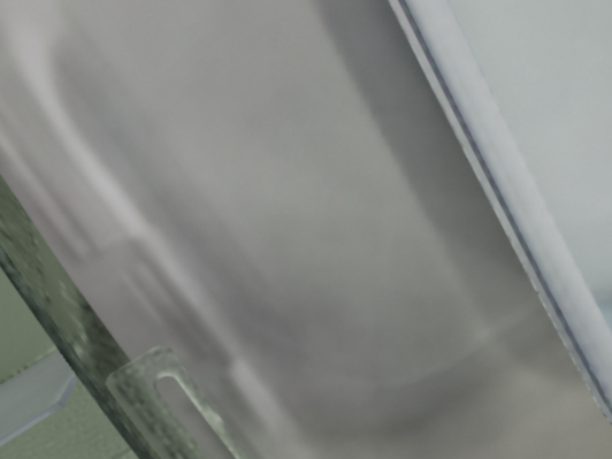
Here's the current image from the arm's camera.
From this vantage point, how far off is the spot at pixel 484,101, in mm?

About 128 millimetres from the camera.

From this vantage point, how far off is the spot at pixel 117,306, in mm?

About 202 millimetres from the camera.

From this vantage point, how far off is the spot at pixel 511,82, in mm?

About 196 millimetres from the camera.

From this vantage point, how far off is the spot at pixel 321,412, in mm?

About 216 millimetres from the camera.

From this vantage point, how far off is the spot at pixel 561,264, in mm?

About 136 millimetres from the camera.

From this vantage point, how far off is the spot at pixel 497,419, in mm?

About 223 millimetres from the camera.

